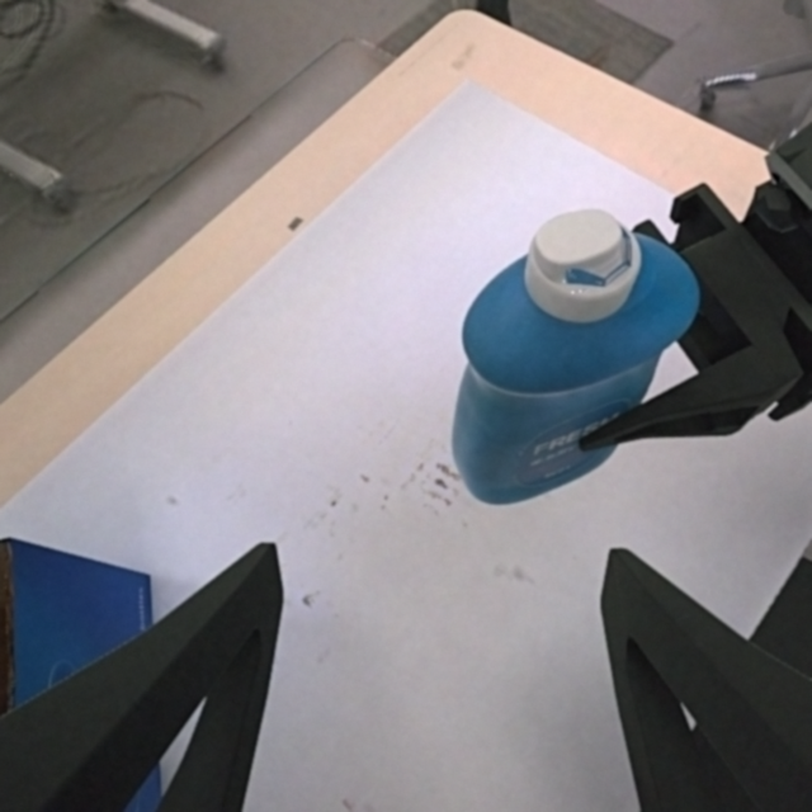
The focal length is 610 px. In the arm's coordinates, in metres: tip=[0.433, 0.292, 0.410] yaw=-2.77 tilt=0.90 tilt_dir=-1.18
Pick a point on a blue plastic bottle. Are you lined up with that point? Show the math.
Blue plastic bottle: pixel (602, 372)
Spot straight below the gripper: (445, 636)
Offset right in the picture: about 0.053 m
Offset up in the picture: about 0.076 m
Picture right, in the arm's axes = (cos(yaw), sin(yaw)) = (cos(-2.77), sin(-2.77)) = (-0.932, -0.363)
Picture up, in the arm's axes = (-sin(yaw), cos(yaw)) = (0.363, -0.932)
Move = offset right * picture right + offset up * picture up = 0.053 * (-0.932, -0.363) + 0.076 * (0.363, -0.932) = (-0.022, -0.090) m
Target = tip + move = (0.433, 0.292) + (-0.022, -0.090) = (0.411, 0.202) m
Distance to move = sqrt((-0.022)^2 + (-0.090)^2) = 0.093 m
Lined up (within 0.02 m)? 0.093 >= 0.02, so no
